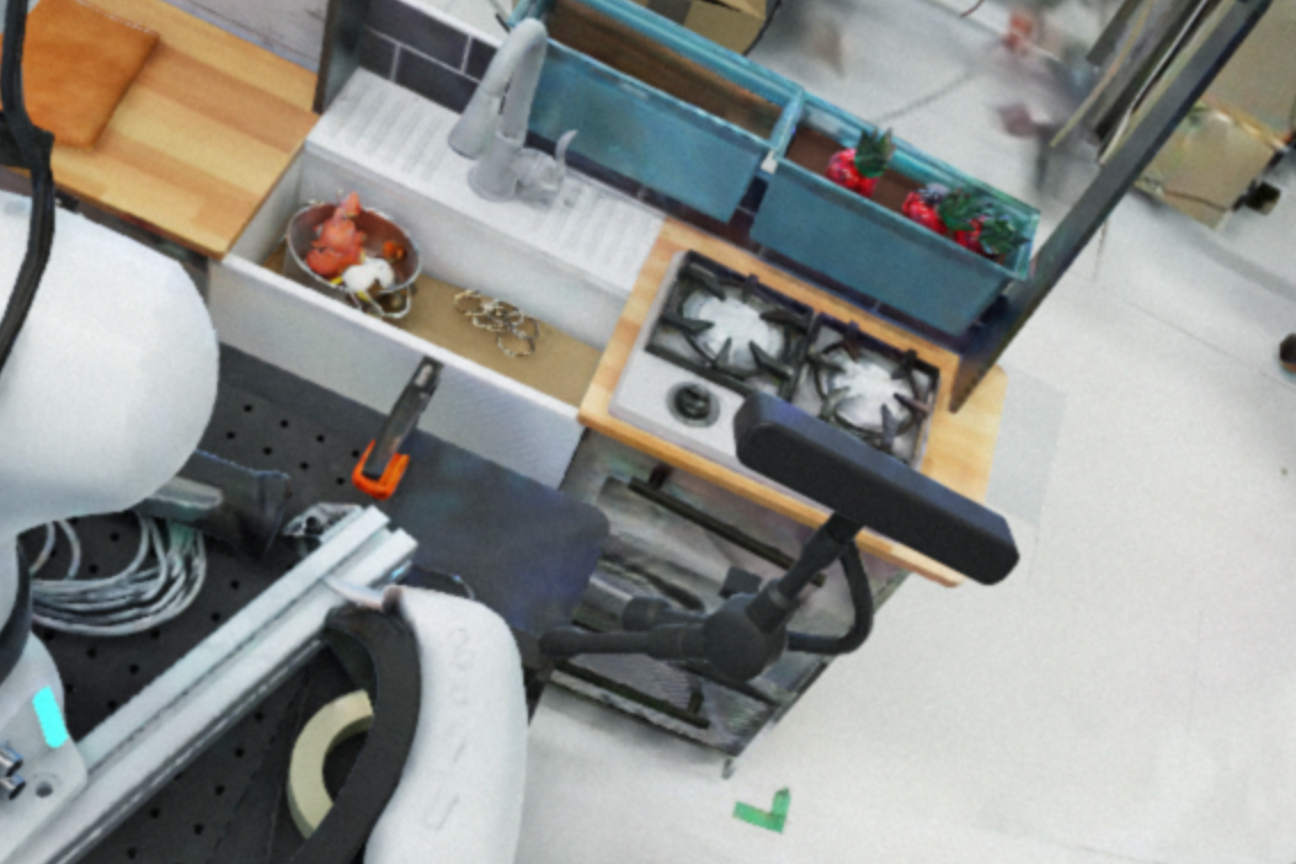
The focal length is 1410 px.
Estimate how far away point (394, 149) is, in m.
1.33
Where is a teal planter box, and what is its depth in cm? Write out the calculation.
Location: (721, 138)
Edge pixels: (603, 165), (673, 23)
Span in the image = sqrt((673 - 603)^2 + (165 - 23)^2) = 158 px
Actual span ≈ 14.6 cm
Distance from the camera = focal length * actual span / span in the image = 1410 * 14.6 / 158 = 130.3 cm
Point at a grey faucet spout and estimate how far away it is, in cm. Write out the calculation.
Location: (515, 49)
Edge pixels: (474, 159), (546, 35)
Span in the image = sqrt((546 - 474)^2 + (159 - 35)^2) = 143 px
Actual span ≈ 12.4 cm
Distance from the camera = focal length * actual span / span in the image = 1410 * 12.4 / 143 = 122.3 cm
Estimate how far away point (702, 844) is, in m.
1.72
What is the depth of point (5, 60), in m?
0.43
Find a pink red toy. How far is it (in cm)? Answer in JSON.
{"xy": [330, 254], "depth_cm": 133.6}
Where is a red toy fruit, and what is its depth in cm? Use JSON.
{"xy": [867, 158], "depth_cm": 127.7}
